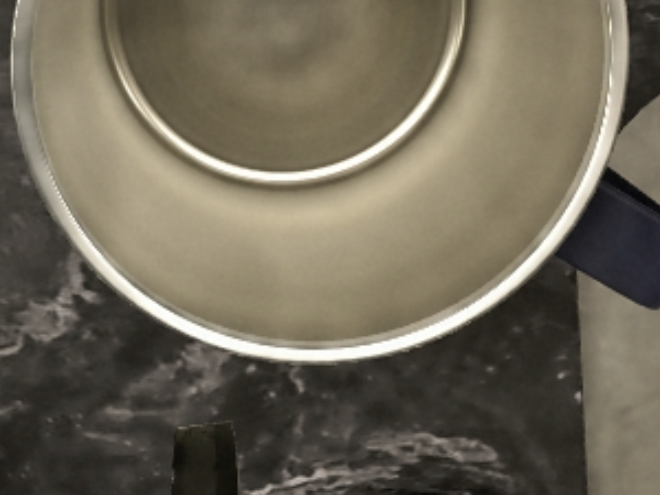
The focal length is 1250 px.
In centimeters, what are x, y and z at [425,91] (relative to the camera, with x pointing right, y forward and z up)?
(2.0, 26.7, 3.3)

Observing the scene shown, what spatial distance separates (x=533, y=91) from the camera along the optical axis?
219 mm

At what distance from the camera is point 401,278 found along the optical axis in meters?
0.213

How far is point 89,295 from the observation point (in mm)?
291

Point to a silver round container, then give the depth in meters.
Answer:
[291, 130], 0.264 meters

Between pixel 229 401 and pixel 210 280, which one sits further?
pixel 229 401

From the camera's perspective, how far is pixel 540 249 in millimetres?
190

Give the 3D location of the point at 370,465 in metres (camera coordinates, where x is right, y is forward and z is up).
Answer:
(0.010, 0.311, -0.053)

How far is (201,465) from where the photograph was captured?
0.487 feet

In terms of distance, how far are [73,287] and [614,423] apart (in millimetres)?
255

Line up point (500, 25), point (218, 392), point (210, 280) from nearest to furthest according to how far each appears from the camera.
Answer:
point (210, 280) → point (500, 25) → point (218, 392)

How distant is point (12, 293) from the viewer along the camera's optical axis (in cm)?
28.9

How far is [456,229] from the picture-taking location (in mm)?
218

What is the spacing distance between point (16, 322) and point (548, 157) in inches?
5.67

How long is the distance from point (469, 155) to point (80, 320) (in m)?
0.107

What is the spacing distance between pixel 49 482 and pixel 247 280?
0.381ft

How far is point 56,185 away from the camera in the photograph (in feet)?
0.590

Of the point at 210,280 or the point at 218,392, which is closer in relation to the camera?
the point at 210,280
